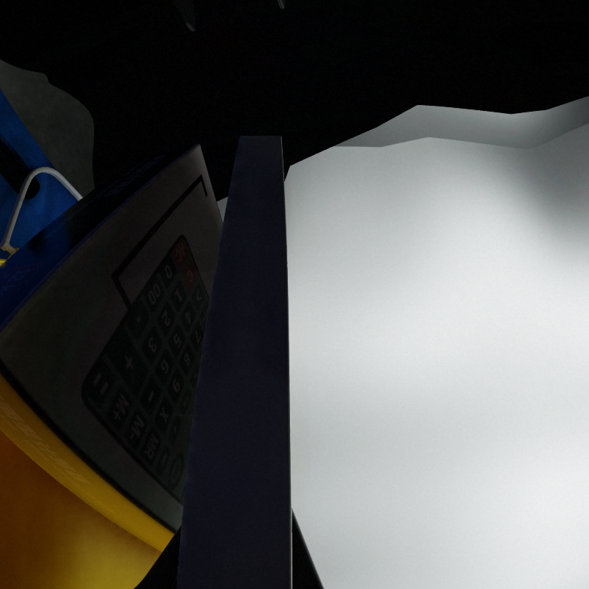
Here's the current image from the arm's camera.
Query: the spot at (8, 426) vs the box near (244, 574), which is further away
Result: The spot at (8, 426) is farther.
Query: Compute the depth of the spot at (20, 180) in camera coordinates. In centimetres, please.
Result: 22.2 cm, roughly.
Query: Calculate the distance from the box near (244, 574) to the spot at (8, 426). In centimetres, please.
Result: It's about 7.6 cm.
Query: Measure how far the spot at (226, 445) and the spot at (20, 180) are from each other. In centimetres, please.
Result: Roughly 28.2 cm.
